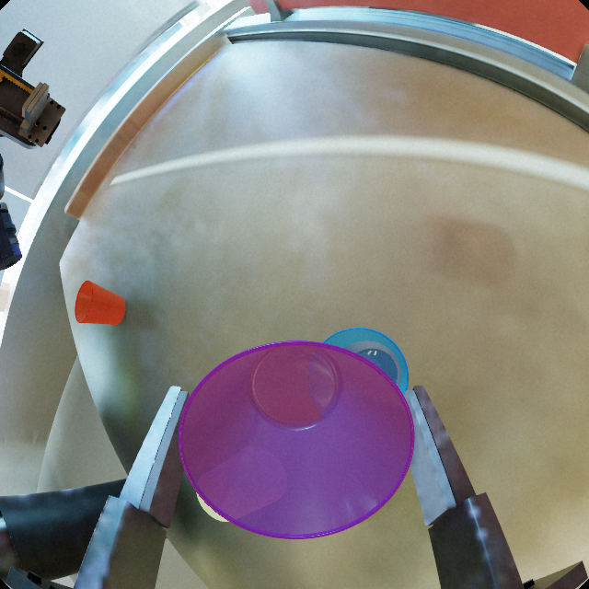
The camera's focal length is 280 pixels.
Estimate the distance between the camera and point (466, 560). -> 39 millimetres or so.
Is the camera more than 100 millimetres away from point (165, 450)? True or false? -> False.
What's the depth of the red plastic cup at (102, 306) in this frame? -> The camera is 417 millimetres from the red plastic cup at (102, 306).
Find which of the purple plastic cup at (274, 465) and point (447, 437) lies farther from the camera. -> That would be the purple plastic cup at (274, 465).
So how far away from us is point (146, 458) in this picture? -> 67 millimetres or so.
